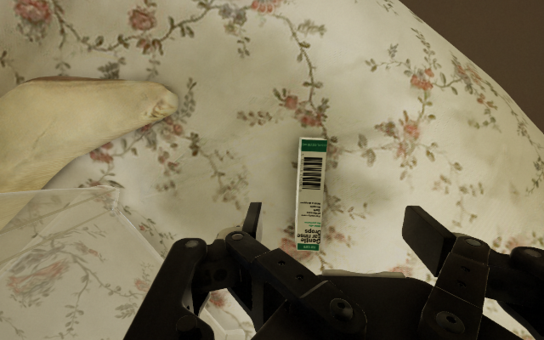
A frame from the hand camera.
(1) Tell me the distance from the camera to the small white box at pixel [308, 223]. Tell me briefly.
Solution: Maybe 22.7 cm.
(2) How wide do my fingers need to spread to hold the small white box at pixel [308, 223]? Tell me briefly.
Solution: Probably around 2.3 cm.
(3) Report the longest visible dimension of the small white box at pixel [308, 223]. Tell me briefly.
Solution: Maybe 10.3 cm.
